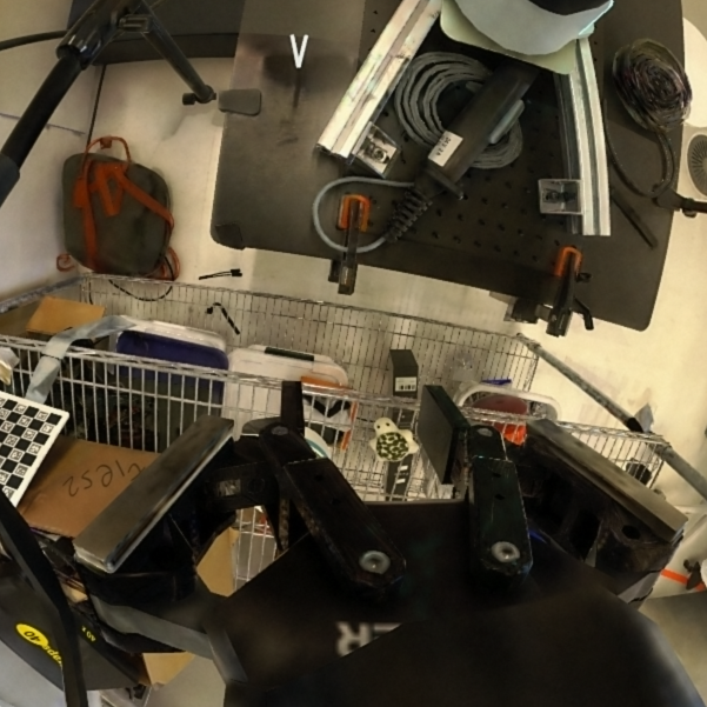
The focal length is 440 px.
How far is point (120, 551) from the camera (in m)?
0.07
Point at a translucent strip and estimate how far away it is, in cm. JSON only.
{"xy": [93, 329], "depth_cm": 69.5}
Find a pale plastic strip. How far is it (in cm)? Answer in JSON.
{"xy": [35, 391], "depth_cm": 61.2}
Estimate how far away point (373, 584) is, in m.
0.07
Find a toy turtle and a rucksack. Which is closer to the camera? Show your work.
Toy turtle: pixel (386, 438), depth ≈ 57.5 cm
Rucksack: pixel (121, 242), depth ≈ 112.5 cm
Compare the depths: 57.5 < 112.5
Answer: toy turtle
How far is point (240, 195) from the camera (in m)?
0.47
